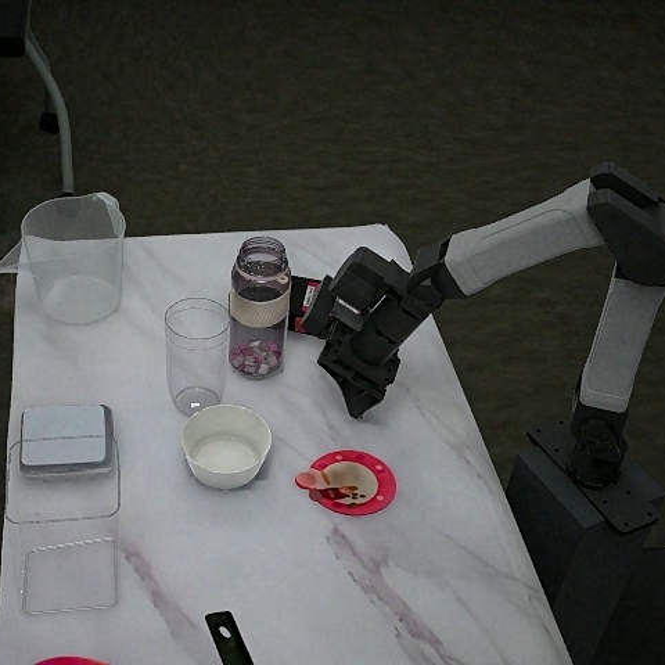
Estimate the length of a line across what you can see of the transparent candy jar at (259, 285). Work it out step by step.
Physical size ≈ 20.3 cm
Edge pixels: (258, 376), (261, 235)
Size in the image = √((261 − 258)² + (376 − 235)²) = 141 px
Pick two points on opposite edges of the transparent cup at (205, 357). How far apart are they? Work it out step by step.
Physical size ≈ 8.0 cm
Edge pixels: (166, 357), (228, 357)
Size in the image = 228 − 166 = 62 px
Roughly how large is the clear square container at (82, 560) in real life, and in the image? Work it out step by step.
Physical size ≈ 20.0 cm
Edge pixels: (62, 437), (64, 615)
Size in the image = √((64 − 62)² + (615 − 437)²) = 178 px
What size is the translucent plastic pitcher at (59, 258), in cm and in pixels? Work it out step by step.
Physical size ≈ 18.4 cm
Edge pixels: (55, 319), (63, 198)
Size in the image = √((63 − 55)² + (319 − 198)²) = 121 px
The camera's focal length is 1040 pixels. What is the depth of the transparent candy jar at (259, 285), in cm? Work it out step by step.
Depth = focal length × physical size / size in the image = 1040 × 20.3 / 141 = 149.7 cm
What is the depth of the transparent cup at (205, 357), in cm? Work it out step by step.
Depth = focal length × physical size / size in the image = 1040 × 8.0 / 62 = 134.2 cm
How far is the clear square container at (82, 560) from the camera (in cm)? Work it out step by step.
Depth = focal length × physical size / size in the image = 1040 × 20.0 / 178 = 116.9 cm
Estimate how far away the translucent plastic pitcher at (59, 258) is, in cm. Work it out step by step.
Depth = focal length × physical size / size in the image = 1040 × 18.4 / 121 = 158.1 cm
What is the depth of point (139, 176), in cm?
320.7
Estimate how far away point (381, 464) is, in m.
1.37
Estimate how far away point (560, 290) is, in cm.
289.1
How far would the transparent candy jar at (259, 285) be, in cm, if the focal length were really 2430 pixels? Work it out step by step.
Depth = focal length × physical size / size in the image = 2430 × 20.3 / 141 = 349.9 cm
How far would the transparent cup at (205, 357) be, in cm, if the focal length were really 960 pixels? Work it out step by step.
Depth = focal length × physical size / size in the image = 960 × 8.0 / 62 = 123.9 cm
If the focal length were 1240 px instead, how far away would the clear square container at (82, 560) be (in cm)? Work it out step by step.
Depth = focal length × physical size / size in the image = 1240 × 20.0 / 178 = 139.3 cm
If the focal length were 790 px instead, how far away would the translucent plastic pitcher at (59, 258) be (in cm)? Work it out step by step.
Depth = focal length × physical size / size in the image = 790 × 18.4 / 121 = 120.1 cm
